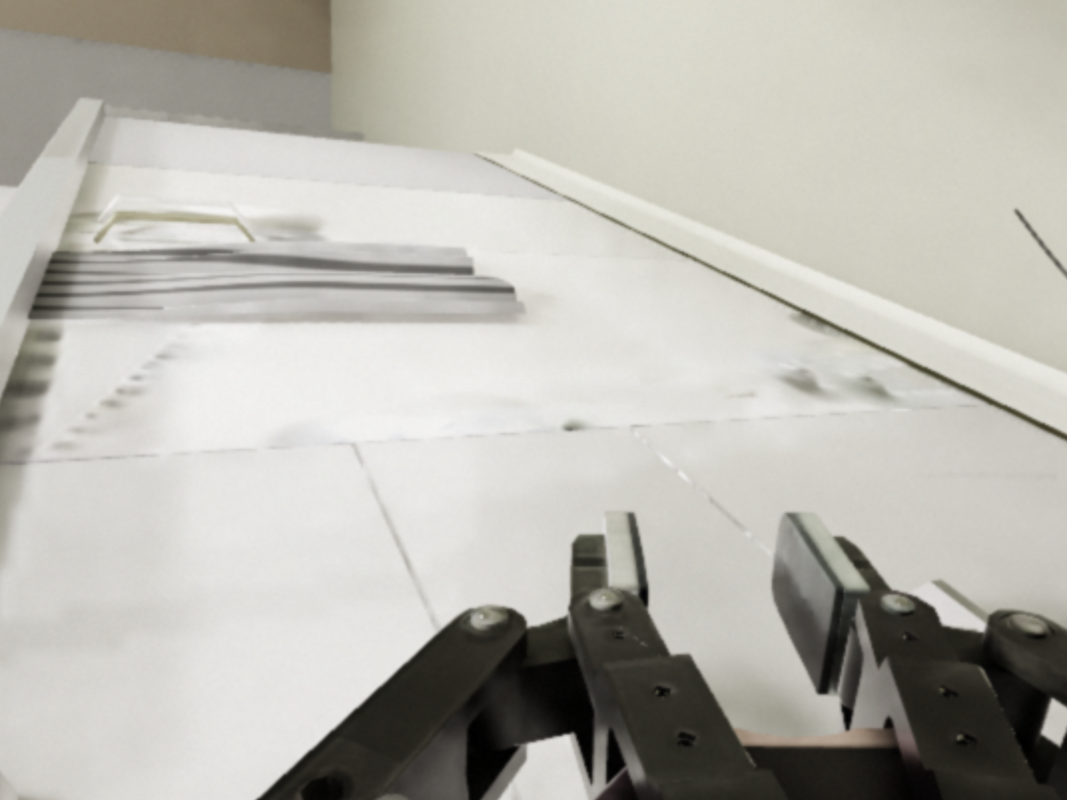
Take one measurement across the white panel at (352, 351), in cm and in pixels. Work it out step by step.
True size ≈ 75.5 cm
Endpoints: (10, 372), (821, 323)
Apparent size = √((821 − 10)² + (372 − 323)²) = 812 px
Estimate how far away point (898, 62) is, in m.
0.918
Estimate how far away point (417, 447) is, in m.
0.487
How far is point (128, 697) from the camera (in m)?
0.281
